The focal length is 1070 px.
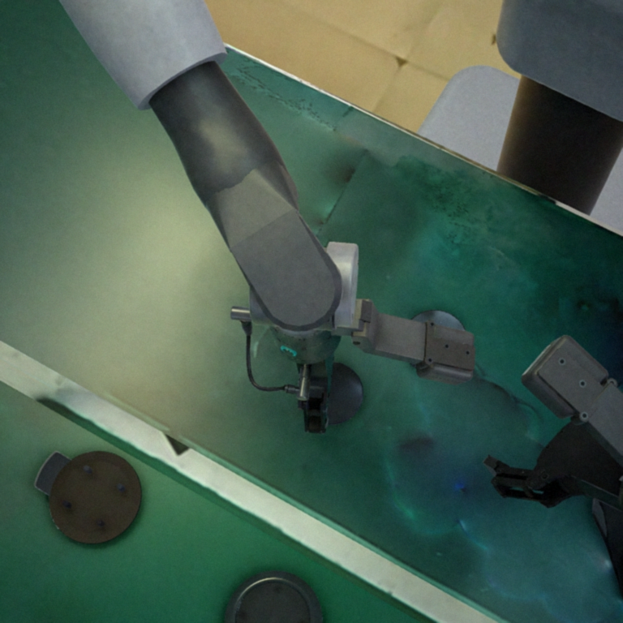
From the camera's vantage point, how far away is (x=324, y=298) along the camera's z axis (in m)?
0.723

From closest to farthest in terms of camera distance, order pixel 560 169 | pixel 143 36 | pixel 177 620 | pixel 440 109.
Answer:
pixel 143 36 → pixel 177 620 → pixel 560 169 → pixel 440 109

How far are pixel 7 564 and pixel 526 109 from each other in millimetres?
690

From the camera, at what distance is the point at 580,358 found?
72.2 centimetres

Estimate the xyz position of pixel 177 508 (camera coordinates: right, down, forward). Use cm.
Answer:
(-12.7, 18.5, 101.3)

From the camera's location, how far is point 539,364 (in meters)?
0.719

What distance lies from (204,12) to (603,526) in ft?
1.886

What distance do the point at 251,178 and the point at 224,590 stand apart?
42.9 centimetres

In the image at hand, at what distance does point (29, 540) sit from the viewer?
3.308 feet

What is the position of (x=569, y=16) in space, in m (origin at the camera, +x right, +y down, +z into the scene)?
(0.220, -0.252, 0.917)

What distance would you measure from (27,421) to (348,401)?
0.314m

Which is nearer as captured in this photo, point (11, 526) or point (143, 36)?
point (143, 36)

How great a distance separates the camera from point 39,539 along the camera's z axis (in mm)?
1008

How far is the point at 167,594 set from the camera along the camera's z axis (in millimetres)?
986

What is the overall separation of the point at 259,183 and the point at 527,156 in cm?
53.9

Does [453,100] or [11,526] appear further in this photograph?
[453,100]

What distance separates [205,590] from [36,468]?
202 mm

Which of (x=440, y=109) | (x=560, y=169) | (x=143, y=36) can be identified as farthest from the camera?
(x=440, y=109)

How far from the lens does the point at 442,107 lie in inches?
66.32

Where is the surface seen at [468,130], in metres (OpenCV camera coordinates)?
(0.244, -0.282, 1.669)

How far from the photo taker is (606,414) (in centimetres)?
71.3

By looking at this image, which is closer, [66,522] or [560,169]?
[66,522]

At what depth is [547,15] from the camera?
3.058 ft
